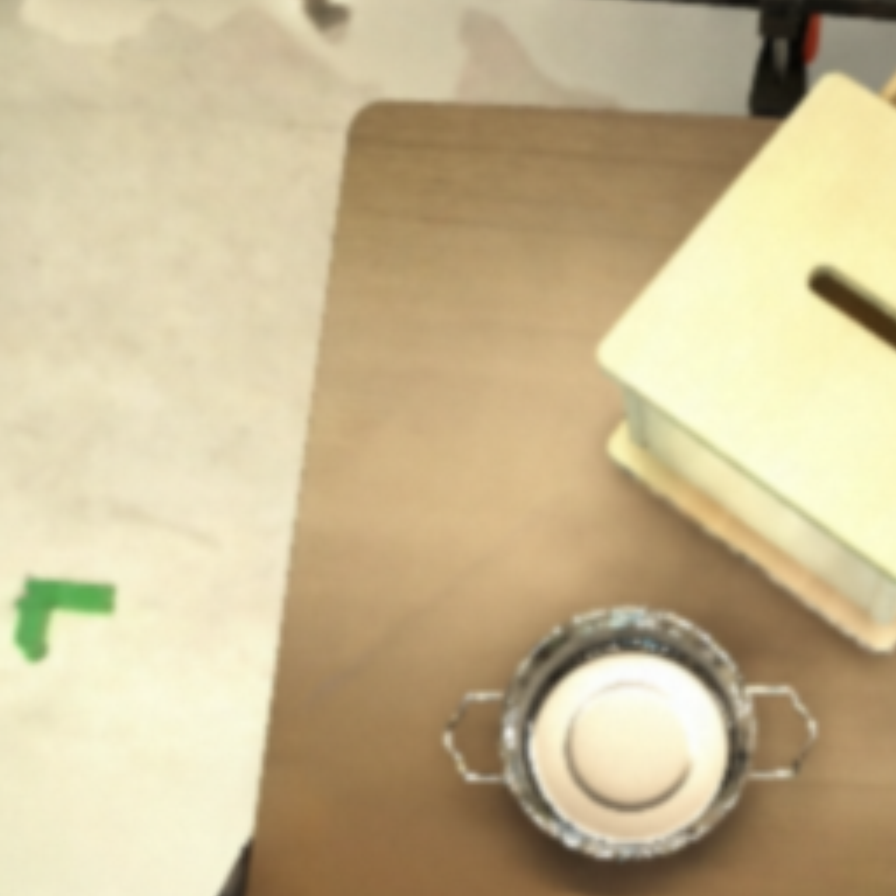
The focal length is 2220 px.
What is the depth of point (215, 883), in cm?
162.2
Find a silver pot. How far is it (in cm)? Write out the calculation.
Position in the image: (596, 691)
Edges: (521, 664), (734, 803)
Size in the image = √((734 − 521)² + (803 − 664)²) = 254 px
True size ≈ 10.1 cm
Distance = focal length × true size / size in the image = 2220 × 10.1 / 254 = 88.3 cm
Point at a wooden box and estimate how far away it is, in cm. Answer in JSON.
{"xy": [852, 484], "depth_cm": 80.9}
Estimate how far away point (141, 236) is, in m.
1.790
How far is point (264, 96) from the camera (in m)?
1.818
